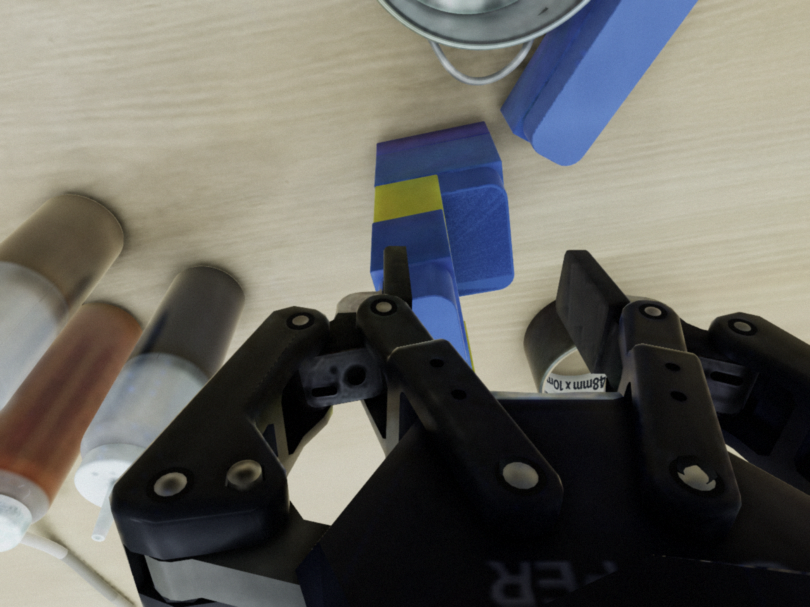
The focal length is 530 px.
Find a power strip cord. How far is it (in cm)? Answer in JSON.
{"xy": [34, 543], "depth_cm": 50.9}
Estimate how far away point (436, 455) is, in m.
0.085
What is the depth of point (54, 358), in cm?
32.0
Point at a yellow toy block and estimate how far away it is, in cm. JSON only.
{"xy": [392, 198], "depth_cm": 24.5}
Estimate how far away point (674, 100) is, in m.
0.296
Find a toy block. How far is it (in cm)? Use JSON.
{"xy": [388, 145], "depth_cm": 29.9}
